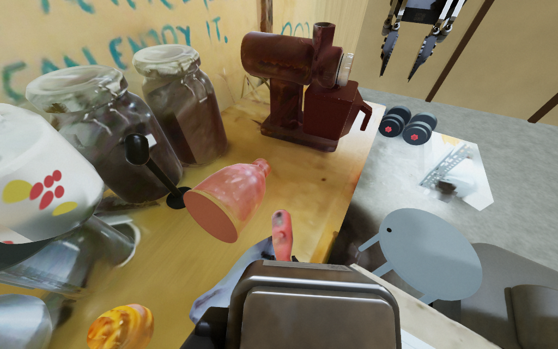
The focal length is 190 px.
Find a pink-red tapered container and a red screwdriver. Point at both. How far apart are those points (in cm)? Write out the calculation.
Pink-red tapered container: at (228, 215), depth ~ 25.2 cm
Red screwdriver: at (281, 236), depth ~ 18.6 cm
Difference across the image ~ 6.9 cm
Depth difference = 25.2 - 18.6 = 6.6 cm
Distance = sqrt(difference across the image**2 + depth difference**2) = sqrt(6.9**2 + 6.6**2) = 9.5 cm
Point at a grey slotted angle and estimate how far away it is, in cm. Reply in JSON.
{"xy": [438, 161], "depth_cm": 124.3}
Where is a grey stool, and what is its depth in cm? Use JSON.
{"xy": [435, 268], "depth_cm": 59.3}
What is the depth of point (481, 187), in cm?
120.8
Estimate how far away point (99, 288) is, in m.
0.265
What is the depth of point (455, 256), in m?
0.616
